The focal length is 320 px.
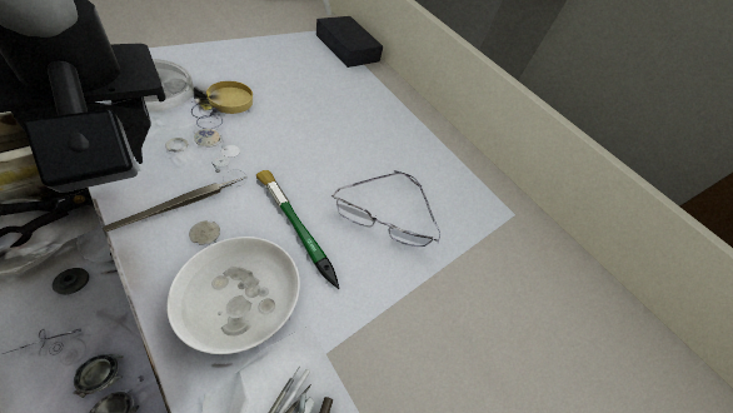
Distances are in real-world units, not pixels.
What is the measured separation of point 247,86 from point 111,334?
0.364 m

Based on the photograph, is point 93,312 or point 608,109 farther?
point 608,109

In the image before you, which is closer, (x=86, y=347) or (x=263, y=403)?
(x=263, y=403)

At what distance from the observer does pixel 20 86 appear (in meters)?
0.242

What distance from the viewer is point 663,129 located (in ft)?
4.258

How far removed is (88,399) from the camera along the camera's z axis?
417 mm

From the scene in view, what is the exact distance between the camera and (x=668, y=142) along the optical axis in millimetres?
1301

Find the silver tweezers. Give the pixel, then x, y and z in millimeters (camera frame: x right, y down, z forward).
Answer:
[171,204], at (-197, -5, 363)

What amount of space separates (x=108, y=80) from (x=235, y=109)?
8.11 inches

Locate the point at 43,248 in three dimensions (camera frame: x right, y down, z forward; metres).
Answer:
(-0.417, 0.050, 0.481)

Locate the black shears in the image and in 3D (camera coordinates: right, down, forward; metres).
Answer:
(45, 219), at (-0.430, 0.013, 0.496)

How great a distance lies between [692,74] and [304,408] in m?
1.776

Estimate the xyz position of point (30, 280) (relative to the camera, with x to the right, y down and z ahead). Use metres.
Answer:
(-0.425, 0.091, 0.477)

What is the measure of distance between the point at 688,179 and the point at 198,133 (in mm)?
1875

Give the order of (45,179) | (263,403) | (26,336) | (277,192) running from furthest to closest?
1. (26,336)
2. (277,192)
3. (263,403)
4. (45,179)

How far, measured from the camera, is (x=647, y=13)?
1.183 m

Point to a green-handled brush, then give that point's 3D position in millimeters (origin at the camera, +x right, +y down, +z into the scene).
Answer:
(284, 205), at (-88, -4, 382)

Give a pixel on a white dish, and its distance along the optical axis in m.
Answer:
(225, 313), 0.308 m

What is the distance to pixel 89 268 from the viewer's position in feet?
1.627

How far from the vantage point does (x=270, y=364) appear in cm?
30.0

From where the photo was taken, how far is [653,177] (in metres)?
1.404
